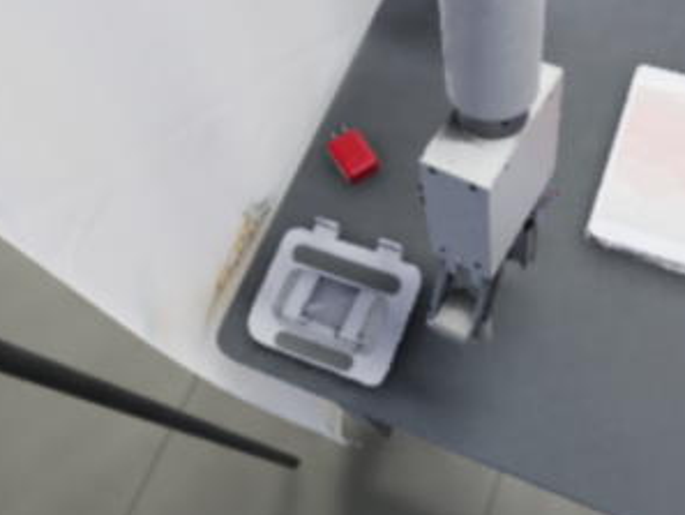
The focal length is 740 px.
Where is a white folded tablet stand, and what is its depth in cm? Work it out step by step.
Position in the image: (351, 287)
Opposite edges: (267, 270), (405, 324)
Apparent size = sqrt((405 - 267)**2 + (324 - 270)**2) = 148 px
True size ~ 14.3 cm
Depth = focal length * true size / apparent size = 740 * 14.3 / 148 = 71.5 cm
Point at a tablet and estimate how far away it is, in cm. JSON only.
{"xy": [679, 121], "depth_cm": 74.0}
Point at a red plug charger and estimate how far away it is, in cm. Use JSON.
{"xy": [347, 146], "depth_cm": 75.4}
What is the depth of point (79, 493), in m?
1.354
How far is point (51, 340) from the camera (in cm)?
148.9
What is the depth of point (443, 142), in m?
0.380
